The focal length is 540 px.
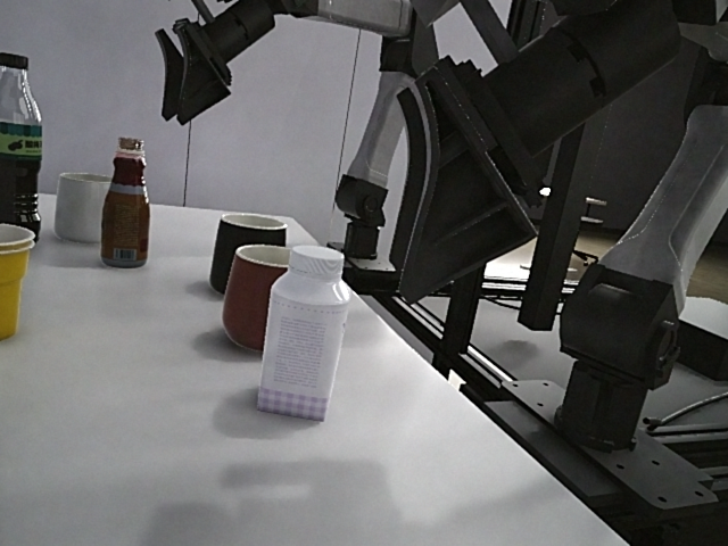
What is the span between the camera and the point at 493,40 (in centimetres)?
30.7

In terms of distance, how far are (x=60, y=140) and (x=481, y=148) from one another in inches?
42.72

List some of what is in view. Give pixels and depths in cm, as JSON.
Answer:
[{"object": "yellow cup", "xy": [9, 240], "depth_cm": 47.9}, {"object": "white bottle", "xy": [290, 369], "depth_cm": 40.5}, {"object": "brown drink bottle", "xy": [125, 237], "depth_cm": 69.0}]

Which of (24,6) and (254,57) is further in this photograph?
(254,57)

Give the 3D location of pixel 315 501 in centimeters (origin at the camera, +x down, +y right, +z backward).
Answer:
(13.8, -2.9, -32.7)

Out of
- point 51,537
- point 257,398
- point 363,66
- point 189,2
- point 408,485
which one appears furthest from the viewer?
point 363,66

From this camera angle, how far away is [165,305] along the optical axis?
23.66 inches

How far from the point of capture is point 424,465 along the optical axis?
382 mm

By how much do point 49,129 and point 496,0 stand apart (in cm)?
109.9

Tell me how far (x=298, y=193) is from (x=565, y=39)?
1.085 metres

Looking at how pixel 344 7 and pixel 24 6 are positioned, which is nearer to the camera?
pixel 344 7

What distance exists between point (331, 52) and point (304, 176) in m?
0.298

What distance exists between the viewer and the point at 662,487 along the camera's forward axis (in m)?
0.416

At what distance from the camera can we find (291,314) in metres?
0.393

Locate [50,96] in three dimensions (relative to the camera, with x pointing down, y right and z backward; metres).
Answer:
(-0.349, -0.618, -1.064)

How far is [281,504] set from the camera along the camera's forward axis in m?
0.319

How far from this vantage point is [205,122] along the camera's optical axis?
1198mm

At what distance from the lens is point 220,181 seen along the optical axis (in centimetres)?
124.9
